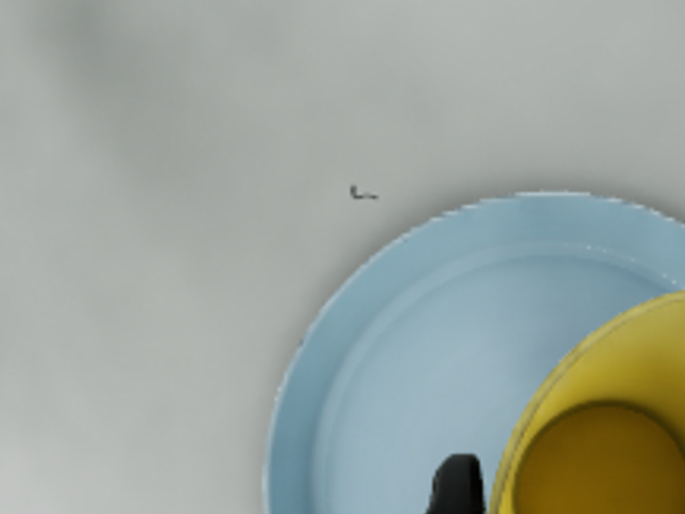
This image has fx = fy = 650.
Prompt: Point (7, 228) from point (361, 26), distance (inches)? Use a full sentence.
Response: The Euclidean distance from point (7, 228) to point (361, 26) measures 6.5 in.

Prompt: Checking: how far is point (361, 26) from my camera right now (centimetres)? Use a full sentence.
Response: From the viewpoint of this photo, point (361, 26) is 25.1 cm away.

